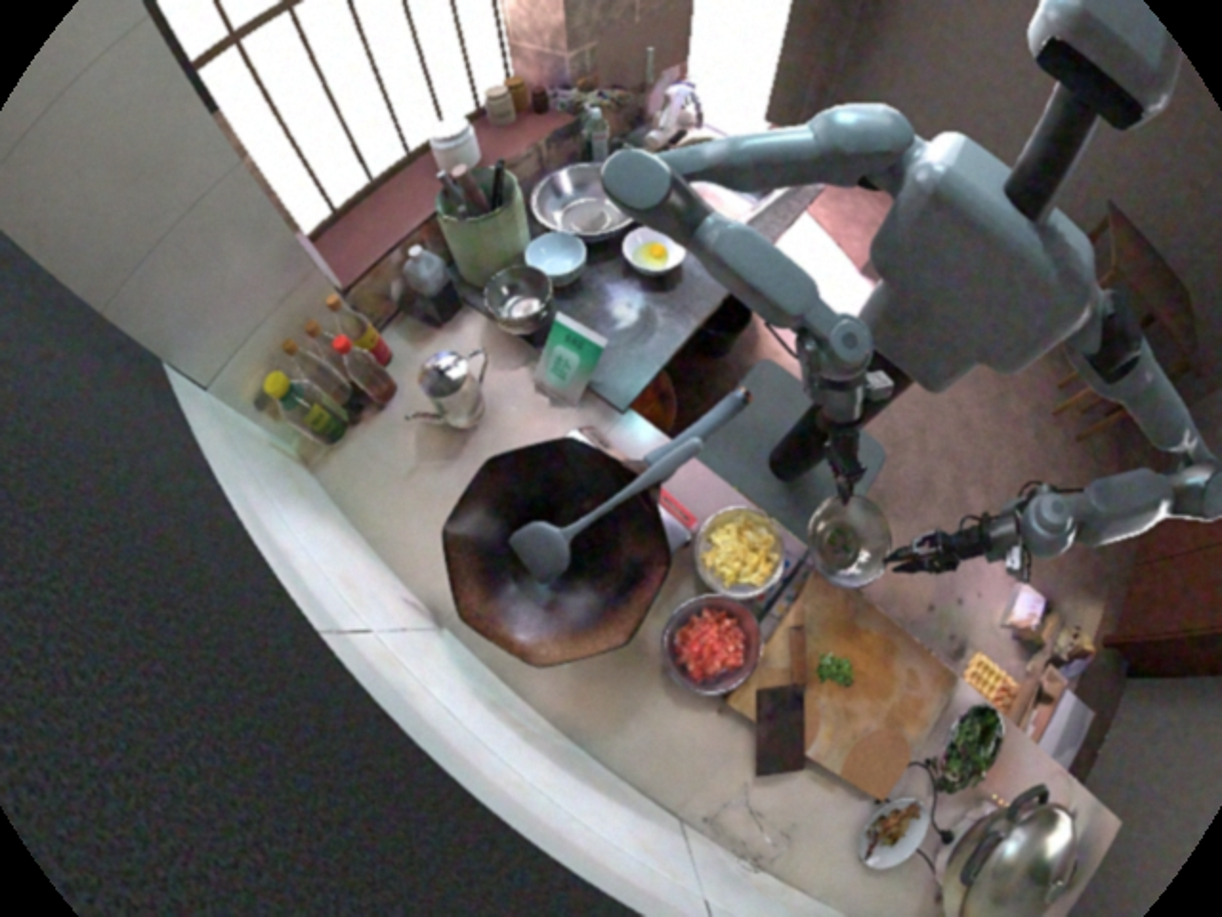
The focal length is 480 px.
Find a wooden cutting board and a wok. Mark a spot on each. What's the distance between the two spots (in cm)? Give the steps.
Wooden cutting board: at (894, 711), depth ~ 76.0 cm
Wok: at (632, 553), depth ~ 72.8 cm
Difference across the image ~ 64.4 cm
Depth difference = 76.0 - 72.8 = 3.2 cm
Total distance = sqrt(difference across the image**2 + depth difference**2) = sqrt(64.4**2 + 3.2**2) = 64.5 cm
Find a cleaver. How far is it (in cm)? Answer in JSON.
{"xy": [774, 703], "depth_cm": 78.0}
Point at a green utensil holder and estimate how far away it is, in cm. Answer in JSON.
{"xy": [497, 228], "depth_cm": 90.3}
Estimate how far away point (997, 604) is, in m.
1.52
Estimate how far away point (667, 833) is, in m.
0.64
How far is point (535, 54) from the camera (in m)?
0.92
